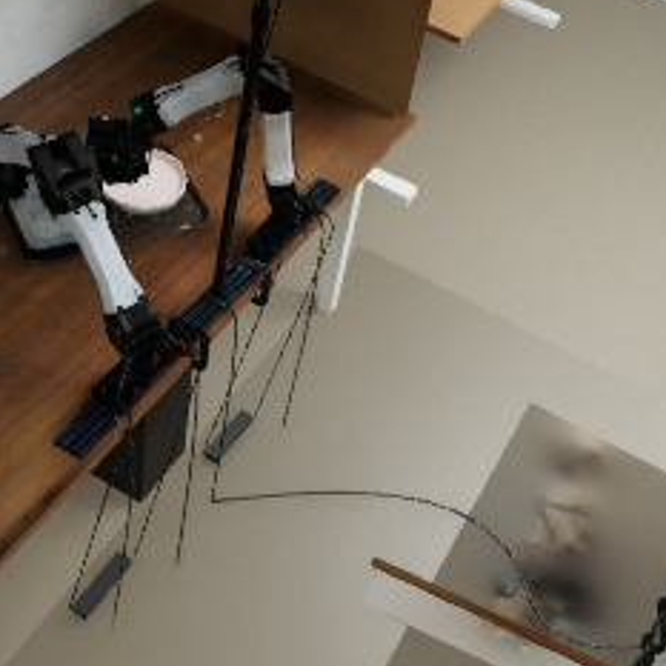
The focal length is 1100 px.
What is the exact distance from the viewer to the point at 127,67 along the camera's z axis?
8.929ft

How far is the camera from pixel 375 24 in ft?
8.54

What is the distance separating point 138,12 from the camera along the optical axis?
2883 millimetres

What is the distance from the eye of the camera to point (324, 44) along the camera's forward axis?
273.1 centimetres

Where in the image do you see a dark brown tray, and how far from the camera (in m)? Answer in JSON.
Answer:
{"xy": [141, 224], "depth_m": 2.366}

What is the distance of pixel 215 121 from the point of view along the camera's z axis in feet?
8.64

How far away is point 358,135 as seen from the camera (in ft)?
8.79

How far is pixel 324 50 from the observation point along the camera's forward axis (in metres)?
2.74
